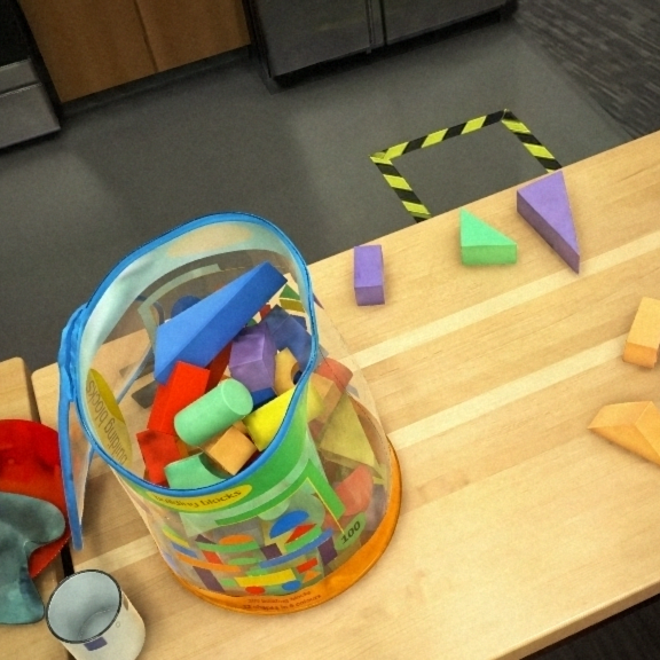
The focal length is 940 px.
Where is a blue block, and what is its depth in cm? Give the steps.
Location: (197, 327)
Endpoints: (154, 363), (285, 283)
Apparent span = sqrt((285 - 154)^2 + (363 - 283)^2) = 153 px
Physical span: about 15.5 cm
Distance from the camera = focal length * physical span / apparent span = 940 * 15.5 / 153 = 95.2 cm
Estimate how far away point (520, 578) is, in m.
0.97
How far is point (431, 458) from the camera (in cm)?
107.8
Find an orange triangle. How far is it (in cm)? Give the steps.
Location: (638, 419)
Endpoints: (630, 451), (653, 404)
Apparent span = sqrt((653 - 630)^2 + (451 - 404)^2) = 52 px
Physical span: about 6.1 cm
Distance from the camera = focal length * physical span / apparent span = 940 * 6.1 / 52 = 110.3 cm
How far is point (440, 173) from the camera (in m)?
2.95
